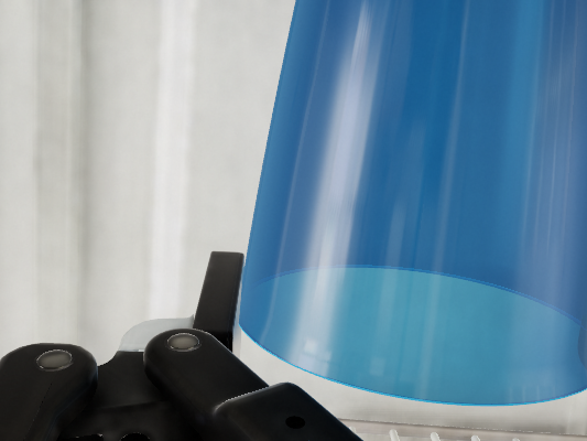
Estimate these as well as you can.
nearer of point [159, 13] and point [159, 425]: point [159, 425]
distance from camera to point [205, 434]: 101 millimetres
nearer the camera, point [330, 417] or point [185, 325]: point [330, 417]
